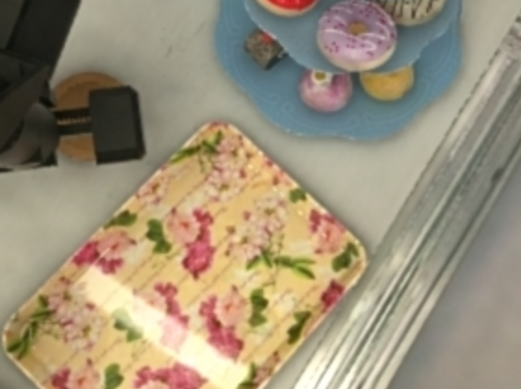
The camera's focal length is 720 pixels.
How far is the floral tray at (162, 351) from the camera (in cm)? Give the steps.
Actual size ≈ 21.4 cm
Edge pixels: (106, 222), (266, 382)
Apparent size = √((266 − 106)² + (382 − 222)²) = 226 px
Distance from the camera = focal length × actual size / apparent size = 720 × 21.4 / 226 = 68.2 cm
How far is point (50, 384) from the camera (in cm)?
65.3
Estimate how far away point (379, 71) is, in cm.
63.3
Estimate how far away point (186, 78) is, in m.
0.741
